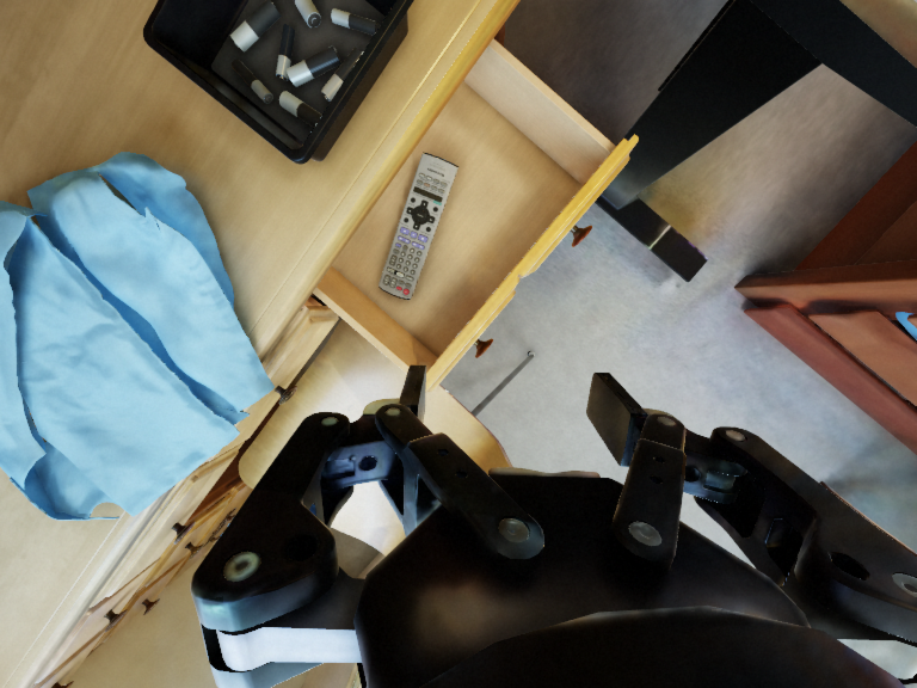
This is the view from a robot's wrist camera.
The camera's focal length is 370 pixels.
- end effector tip to the remote control @ 395,272 distance: 390 millimetres
- fingertips to the blue cloth @ 160,344: 398 millimetres
- Wrist camera up/down from the gripper axis toward the large battery @ 263,23: up
- jaws-to-small battery @ 371,25 translation: 95 millimetres to the left, 224 millimetres up, 255 millimetres forward
- pixel 527,235 horizontal offset from tool tip: 80 millimetres to the right
- the large battery @ 263,23 axial distance ahead of gripper: 266 millimetres
- TCP aim correction toward pixel 134,232: 303 millimetres to the left, 53 millimetres up
